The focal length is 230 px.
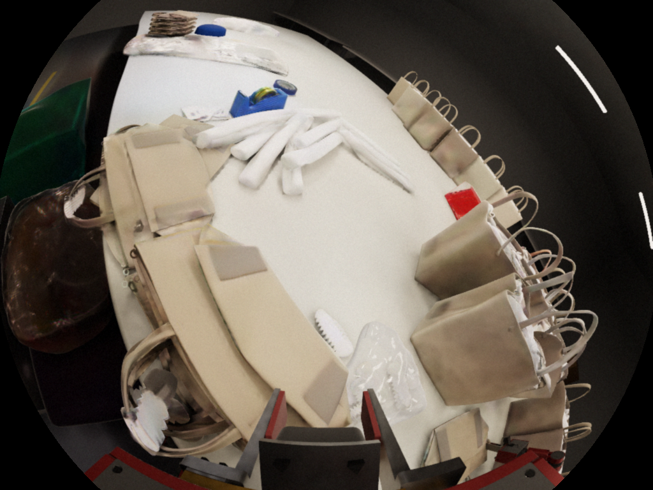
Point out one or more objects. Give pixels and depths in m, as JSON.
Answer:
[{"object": "flat clear plastic packaging", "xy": [201, 44], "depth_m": 0.862}, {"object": "folded tote", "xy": [219, 339], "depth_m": 0.235}, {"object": "upright stuffed beige tote", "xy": [481, 356], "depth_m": 0.396}]

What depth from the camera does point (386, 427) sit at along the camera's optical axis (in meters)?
0.083

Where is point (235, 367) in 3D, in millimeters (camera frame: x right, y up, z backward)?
(-106, -143, -227)

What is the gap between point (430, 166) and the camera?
1.423 m

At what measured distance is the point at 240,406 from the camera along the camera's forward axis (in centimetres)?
20.1

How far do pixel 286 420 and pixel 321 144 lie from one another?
2.435 ft

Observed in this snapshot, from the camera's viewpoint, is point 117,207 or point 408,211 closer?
point 117,207

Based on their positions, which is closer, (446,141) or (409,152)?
(409,152)

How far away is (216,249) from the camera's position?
0.292 meters

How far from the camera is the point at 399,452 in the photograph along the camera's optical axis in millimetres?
65

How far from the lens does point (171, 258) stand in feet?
0.834

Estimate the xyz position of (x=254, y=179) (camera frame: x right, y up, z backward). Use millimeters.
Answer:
(-182, 165, -543)

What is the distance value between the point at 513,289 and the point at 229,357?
1.874 feet

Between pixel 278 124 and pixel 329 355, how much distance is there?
0.718 meters

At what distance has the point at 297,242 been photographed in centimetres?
55.0

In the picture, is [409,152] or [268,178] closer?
[268,178]

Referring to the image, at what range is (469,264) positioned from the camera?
56.6 centimetres

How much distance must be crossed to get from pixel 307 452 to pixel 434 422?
0.699 metres
